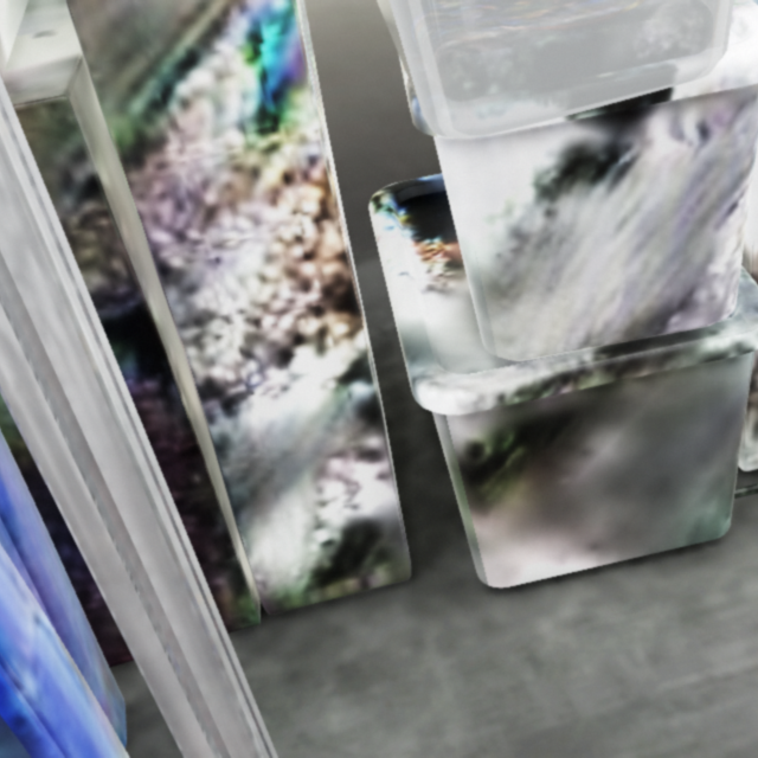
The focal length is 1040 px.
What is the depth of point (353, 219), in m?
1.716
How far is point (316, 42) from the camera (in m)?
2.497
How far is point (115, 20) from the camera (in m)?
0.678
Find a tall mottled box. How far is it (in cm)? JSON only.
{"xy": [325, 533], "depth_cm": 98.4}
